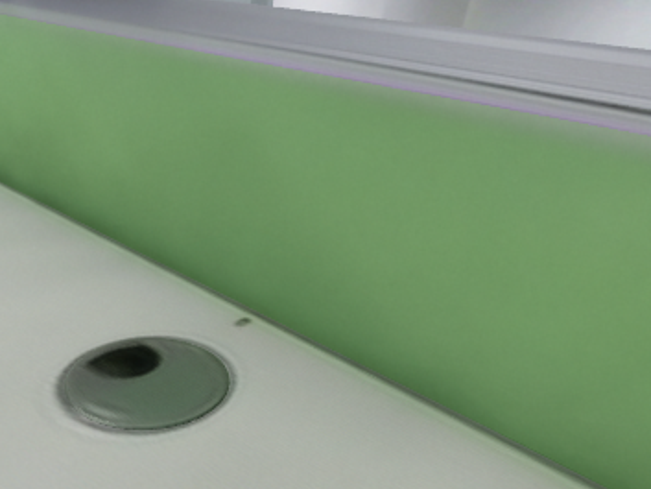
> quick q: pixel (266, 482) farther from cam than pixel (78, 52)? (Y/N)
N
> please estimate depth for pixel (255, 209)
26.5 cm.
> How far from the camera would you say the oval disc at (168, 392) is?
About 18.0 cm.
